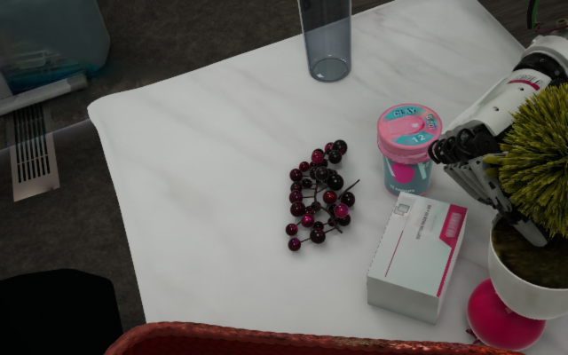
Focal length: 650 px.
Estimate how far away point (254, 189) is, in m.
0.869
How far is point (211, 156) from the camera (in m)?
0.917
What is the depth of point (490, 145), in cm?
53.2
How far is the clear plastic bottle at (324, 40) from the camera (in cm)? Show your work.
Real size ≈ 6.9 cm
Opposite edges: (303, 41), (351, 40)
Size in the image = √((351 - 303)² + (41 - 40)²) = 48 px
Distance = focal length × real size / size in the image = 650 × 6.9 / 48 = 93.4 cm
